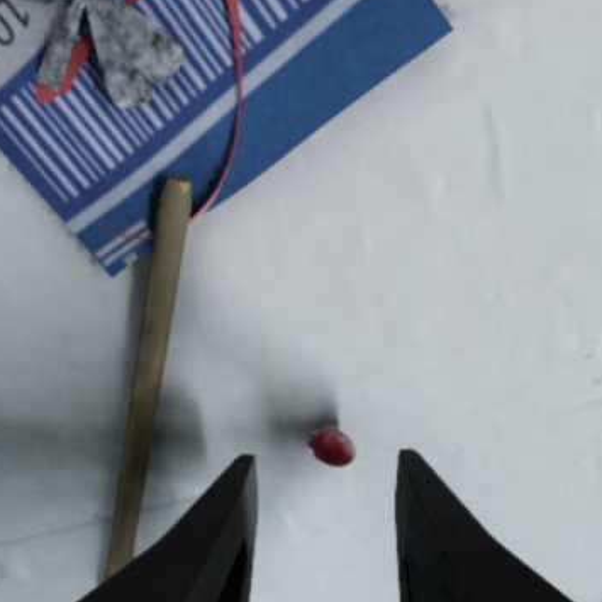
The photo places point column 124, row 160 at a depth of 0.102 m.
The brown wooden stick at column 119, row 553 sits 0.141 m from the camera.
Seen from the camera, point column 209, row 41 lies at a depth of 0.091 m.
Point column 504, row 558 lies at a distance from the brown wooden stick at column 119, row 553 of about 0.102 m.
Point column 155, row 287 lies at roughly 0.107 m from the camera.
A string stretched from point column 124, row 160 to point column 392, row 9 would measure 0.049 m.
